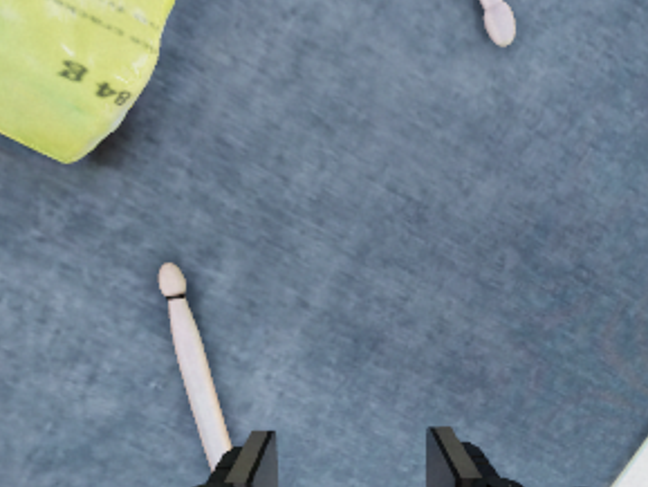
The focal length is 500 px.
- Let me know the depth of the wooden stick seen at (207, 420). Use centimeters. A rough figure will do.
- 28 cm
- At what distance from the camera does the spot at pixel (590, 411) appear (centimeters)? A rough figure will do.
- 28 cm
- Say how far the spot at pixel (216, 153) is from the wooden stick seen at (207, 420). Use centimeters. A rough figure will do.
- 15 cm
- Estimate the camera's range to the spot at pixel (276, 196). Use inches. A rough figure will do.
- 11 in
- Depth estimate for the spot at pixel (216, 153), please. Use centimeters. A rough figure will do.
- 29 cm
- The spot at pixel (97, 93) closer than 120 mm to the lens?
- no
